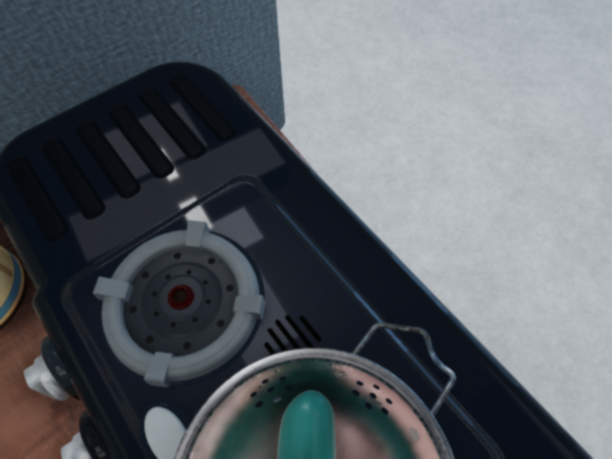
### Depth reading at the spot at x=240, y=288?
9.0 inches.

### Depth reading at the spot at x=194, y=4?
12.8 inches.

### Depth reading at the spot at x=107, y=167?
10.9 inches.

